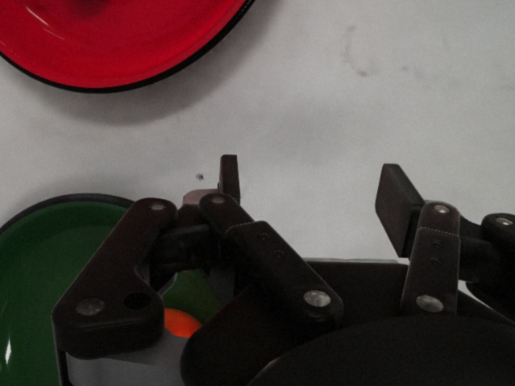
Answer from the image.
Can you confirm pixel column 82, row 110 lies to the right of the end effector? (Y/N) Answer: N
Forward distance along the approach axis, fingertips to pixel column 203, row 288? Answer: 78 mm
Quick one: lateral offset from the jaws to pixel column 203, row 288? Answer: 51 mm to the left
Is pixel column 82, row 110 still farther away than 70 mm along the line the tool tip is pointing? (Y/N) Answer: Y
